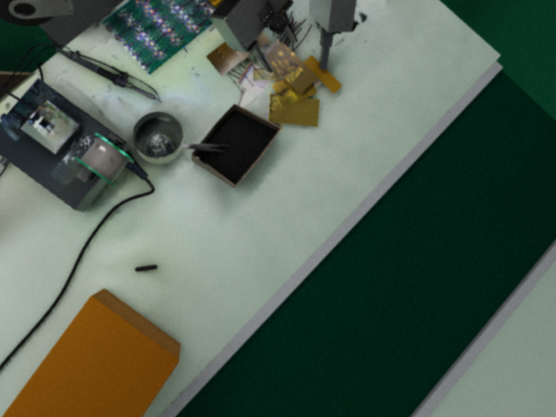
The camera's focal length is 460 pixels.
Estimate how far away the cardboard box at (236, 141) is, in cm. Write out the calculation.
Real size ~ 13.5 cm
Edge pixels: (211, 173), (257, 115)
Size in the image = sqrt((257 - 211)**2 + (173 - 115)**2) = 74 px
Distance from the camera = focal length * real size / size in the image = 460 * 13.5 / 74 = 83.9 cm
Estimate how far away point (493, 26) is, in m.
1.856
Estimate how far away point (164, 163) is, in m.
0.855
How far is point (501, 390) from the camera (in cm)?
83.4
